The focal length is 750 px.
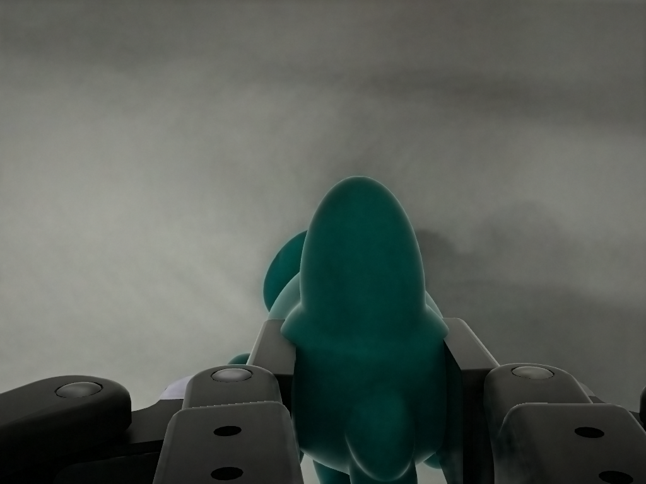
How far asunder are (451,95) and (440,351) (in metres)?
0.102

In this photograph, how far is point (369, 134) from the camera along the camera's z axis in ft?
0.671

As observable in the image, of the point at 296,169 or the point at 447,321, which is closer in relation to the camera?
the point at 447,321

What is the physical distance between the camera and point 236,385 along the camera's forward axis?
9.2 cm

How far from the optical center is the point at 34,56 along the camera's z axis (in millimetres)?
208

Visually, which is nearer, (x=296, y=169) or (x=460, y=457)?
(x=460, y=457)

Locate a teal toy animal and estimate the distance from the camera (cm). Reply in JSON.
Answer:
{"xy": [362, 247], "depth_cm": 11.6}

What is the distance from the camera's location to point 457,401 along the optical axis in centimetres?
10.9

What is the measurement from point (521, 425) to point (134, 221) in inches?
6.22

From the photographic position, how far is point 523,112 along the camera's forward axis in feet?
0.664

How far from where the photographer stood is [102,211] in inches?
8.22

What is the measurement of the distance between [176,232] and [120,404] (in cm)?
12.2

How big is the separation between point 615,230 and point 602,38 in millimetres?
52

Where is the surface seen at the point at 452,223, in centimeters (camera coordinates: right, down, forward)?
(3.5, -0.5, 20.4)

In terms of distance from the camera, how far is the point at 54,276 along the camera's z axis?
0.210 meters

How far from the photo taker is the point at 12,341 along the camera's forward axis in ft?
0.692

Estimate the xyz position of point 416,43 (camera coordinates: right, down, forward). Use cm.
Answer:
(2.5, -5.4, 20.3)

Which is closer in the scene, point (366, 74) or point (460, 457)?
point (460, 457)
